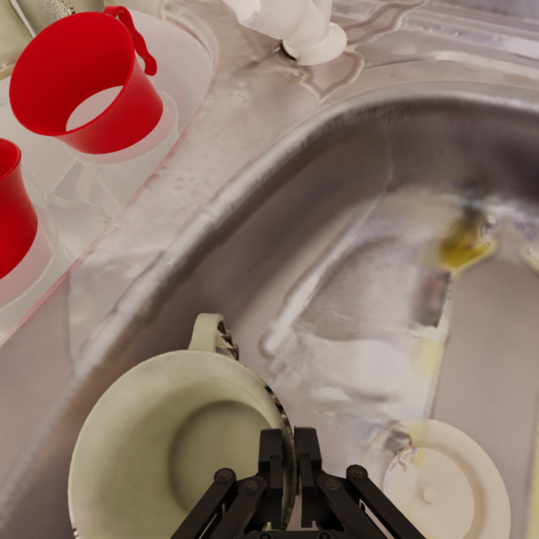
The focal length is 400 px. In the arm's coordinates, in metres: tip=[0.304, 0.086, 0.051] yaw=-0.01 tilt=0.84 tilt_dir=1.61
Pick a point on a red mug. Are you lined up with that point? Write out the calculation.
Red mug: pixel (105, 46)
Spot straight below the gripper: (294, 455)
Offset right in the image ≈ -0.113 m
Offset up in the image ≈ 0.250 m
Image right, in the arm's axes = (cos(yaw), sin(yaw)) = (cos(-0.01), sin(-0.01)) = (1.000, -0.010)
Image up, in the arm's axes = (-sin(yaw), cos(yaw)) = (0.010, 1.000)
Move = offset right × image right + offset up × image up = -0.113 × (1.000, -0.010) + 0.250 × (0.010, 1.000) = (-0.111, 0.251) m
New position = tip + move = (0.304, 0.086) + (-0.111, 0.251) = (0.193, 0.337) m
Length of the move = √((-0.111)² + 0.251²) = 0.274 m
Lined up (within 0.02 m)? 0.274 ≥ 0.02, so no
